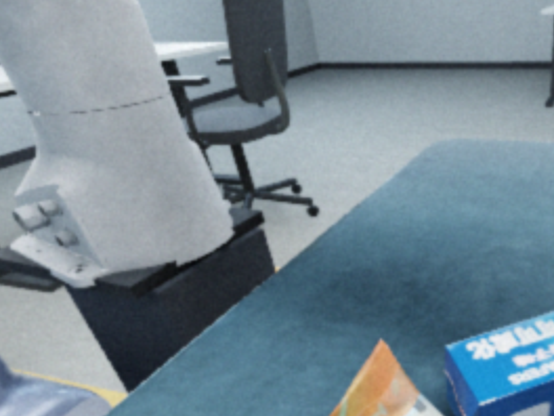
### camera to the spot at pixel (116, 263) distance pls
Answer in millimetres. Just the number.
521

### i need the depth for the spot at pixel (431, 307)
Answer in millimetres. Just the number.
365

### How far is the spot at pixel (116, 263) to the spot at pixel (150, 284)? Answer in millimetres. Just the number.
38

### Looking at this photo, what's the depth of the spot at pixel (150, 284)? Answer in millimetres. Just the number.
503

